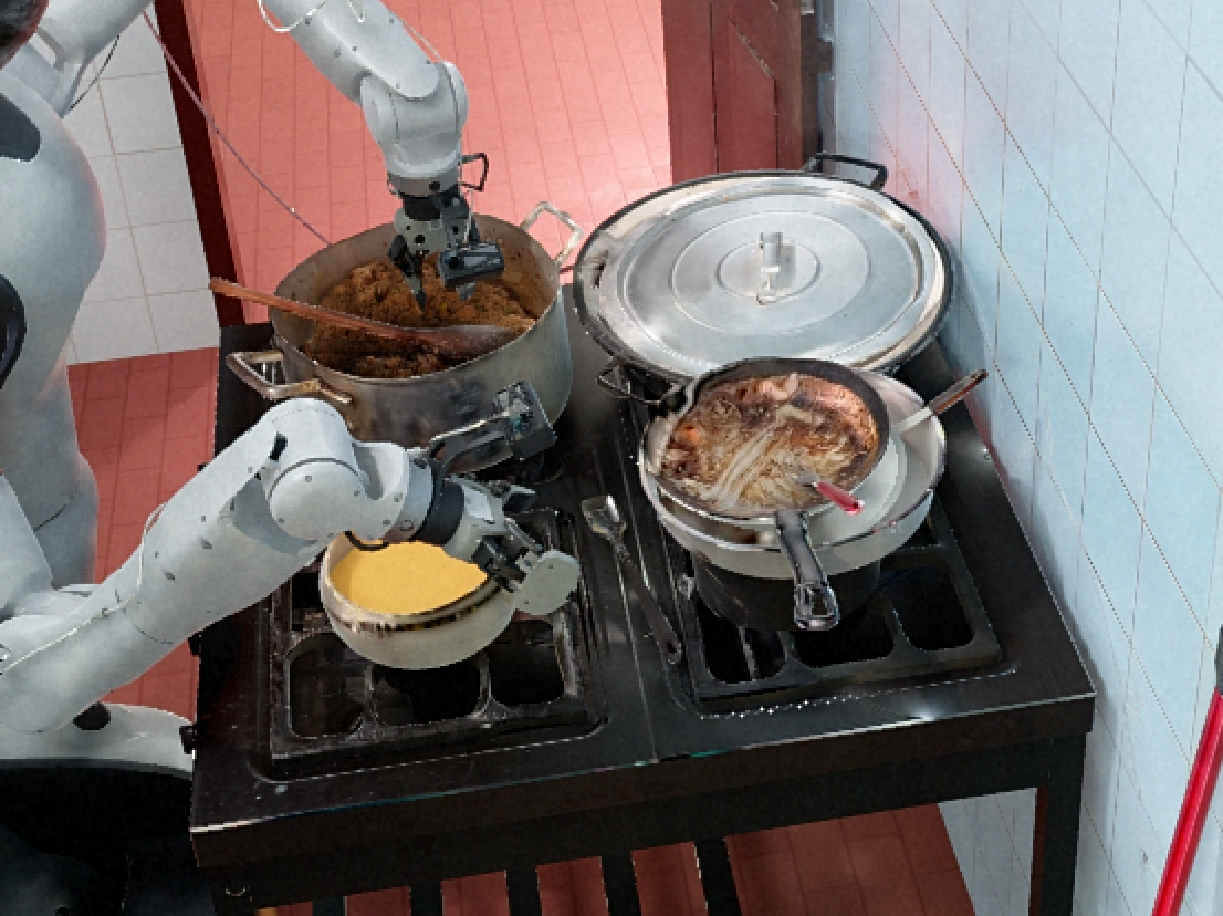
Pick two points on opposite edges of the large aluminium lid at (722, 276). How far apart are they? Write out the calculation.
Physical size ~ 39.4 cm
Edges: (599, 286), (941, 261)
Apparent size = sqrt((941 - 599)**2 + (286 - 261)**2) = 343 px
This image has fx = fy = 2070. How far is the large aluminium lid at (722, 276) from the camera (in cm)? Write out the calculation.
Depth = focal length * physical size / apparent size = 2070 * 39.4 / 343 = 237.8 cm
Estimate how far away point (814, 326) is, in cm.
229.6
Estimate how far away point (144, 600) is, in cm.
169.3
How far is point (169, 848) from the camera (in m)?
2.629
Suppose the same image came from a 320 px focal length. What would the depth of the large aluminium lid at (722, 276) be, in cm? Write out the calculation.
Depth = focal length * physical size / apparent size = 320 * 39.4 / 343 = 36.8 cm
